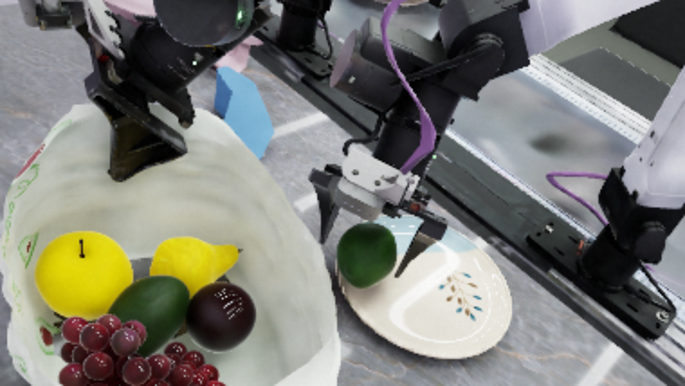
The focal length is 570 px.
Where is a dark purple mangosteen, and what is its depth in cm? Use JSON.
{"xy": [235, 316], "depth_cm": 49.4}
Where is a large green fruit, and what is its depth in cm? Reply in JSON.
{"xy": [375, 258], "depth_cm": 58.4}
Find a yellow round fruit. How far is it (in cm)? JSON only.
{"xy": [89, 276], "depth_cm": 47.6}
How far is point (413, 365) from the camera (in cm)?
57.9
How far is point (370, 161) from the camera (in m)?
0.48
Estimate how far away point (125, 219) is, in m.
0.57
